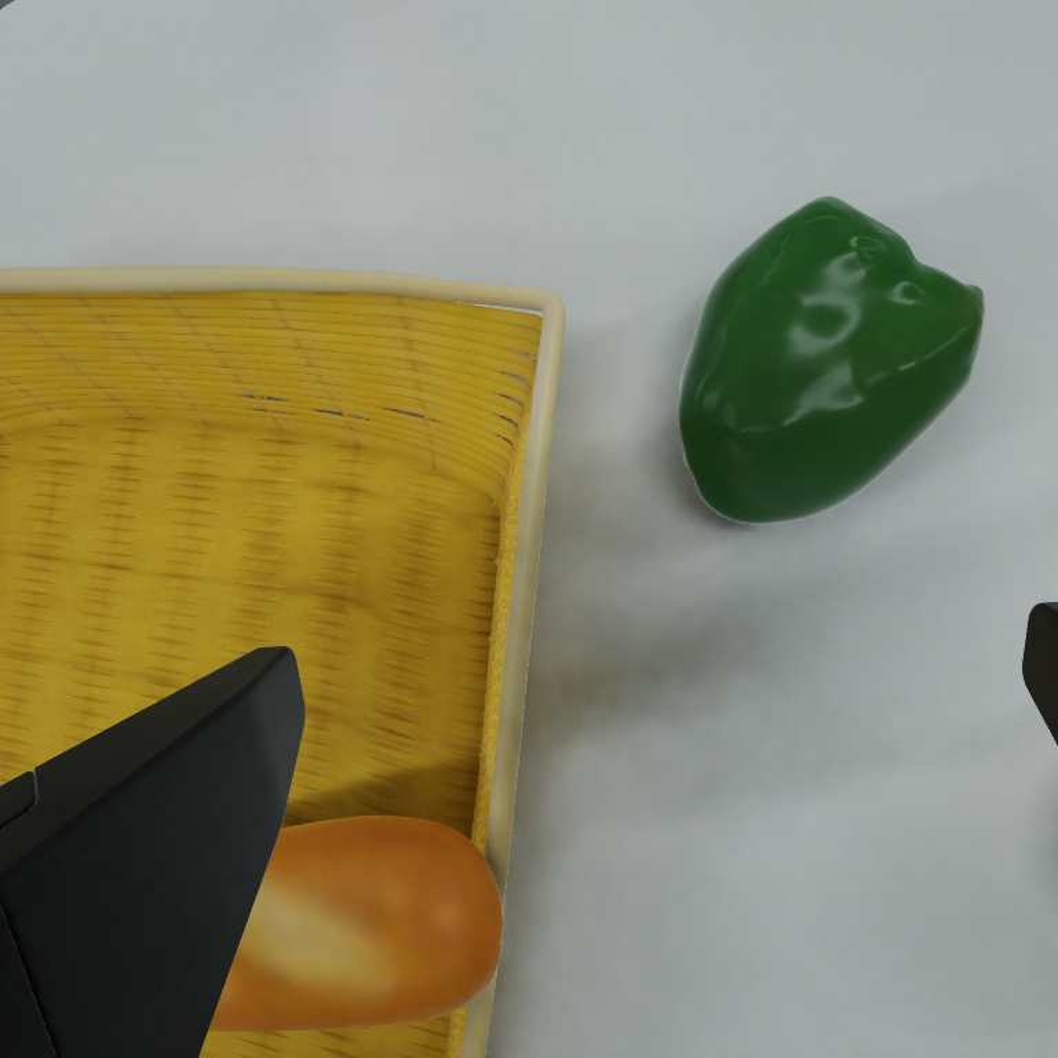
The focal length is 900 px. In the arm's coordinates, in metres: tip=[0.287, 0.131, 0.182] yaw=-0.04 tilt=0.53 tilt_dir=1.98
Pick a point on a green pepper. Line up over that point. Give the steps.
Green pepper: pixel (784, 379)
Where the gripper would land: (756, 628)
Gap right in the picture: about 0.017 m
Gap up in the picture: about 0.069 m
Picture right, in the arm's axes = (cos(yaw), sin(yaw)) = (cos(-0.04), sin(-0.04)) = (0.999, -0.040)
Picture up, in the arm's axes = (-sin(yaw), cos(yaw)) = (0.040, 0.999)
Move = gap right * picture right + gap up * picture up = 0.017 * (0.999, -0.040) + 0.069 * (0.040, 0.999) = (0.020, 0.068) m
Target = tip + move = (0.287, 0.131) + (0.020, 0.068) = (0.307, 0.199) m
Distance to move = sqrt(0.020^2 + 0.068^2) = 0.071 m
Lined up before moving (within 0.02 m)? 0.071 >= 0.02, so no
